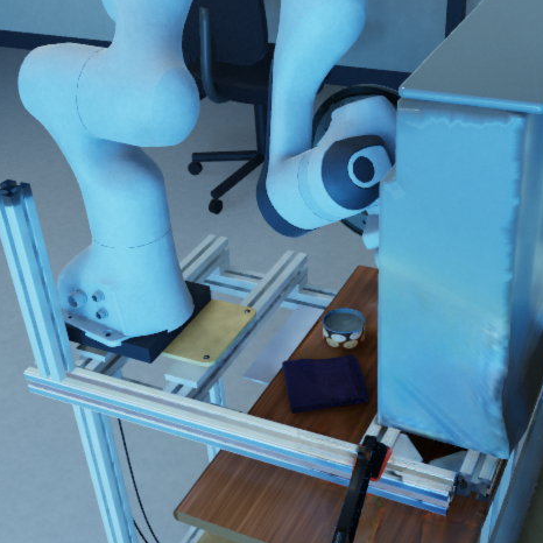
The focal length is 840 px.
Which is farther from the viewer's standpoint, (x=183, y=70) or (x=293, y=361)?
(x=293, y=361)

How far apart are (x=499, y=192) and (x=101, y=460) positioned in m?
0.825

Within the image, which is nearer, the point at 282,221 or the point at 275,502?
the point at 275,502

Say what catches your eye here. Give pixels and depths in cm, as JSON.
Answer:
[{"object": "patterned round container", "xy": [340, 323], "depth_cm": 127.7}, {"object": "dark folded cloth", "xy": [332, 373], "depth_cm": 120.2}, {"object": "washing machine", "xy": [498, 167], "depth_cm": 80.3}]

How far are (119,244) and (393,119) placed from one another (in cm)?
39.3

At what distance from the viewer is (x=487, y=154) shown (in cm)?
80.1

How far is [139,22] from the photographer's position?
3.353 feet

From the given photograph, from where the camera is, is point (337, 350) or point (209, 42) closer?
point (337, 350)

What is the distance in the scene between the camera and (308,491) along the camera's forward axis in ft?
3.370

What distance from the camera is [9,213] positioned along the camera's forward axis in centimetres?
103.8

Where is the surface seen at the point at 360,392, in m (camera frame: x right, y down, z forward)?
(0.125, 0.169, 1.168)

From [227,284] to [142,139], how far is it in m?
0.536

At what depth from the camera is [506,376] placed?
93.1 cm

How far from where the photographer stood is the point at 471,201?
0.834 meters

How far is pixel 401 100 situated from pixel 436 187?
0.306ft

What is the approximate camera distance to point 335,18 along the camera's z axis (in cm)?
104.7

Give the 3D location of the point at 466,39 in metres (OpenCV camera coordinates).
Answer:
(0.212, -0.251, 0.925)

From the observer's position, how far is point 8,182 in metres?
1.057
